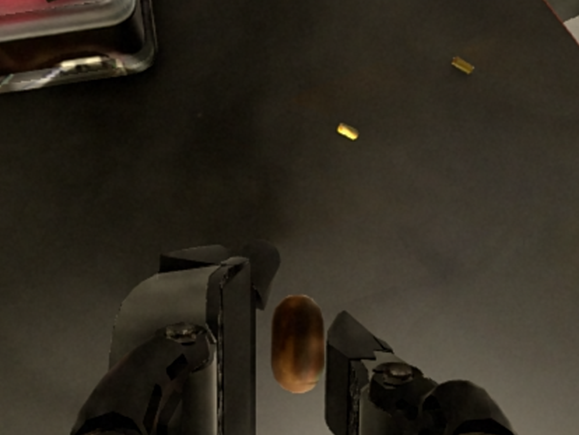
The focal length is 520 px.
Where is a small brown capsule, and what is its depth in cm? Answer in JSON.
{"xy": [301, 325], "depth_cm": 13.6}
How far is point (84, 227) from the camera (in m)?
0.243
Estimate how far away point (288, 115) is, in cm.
26.1
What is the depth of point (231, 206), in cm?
24.7
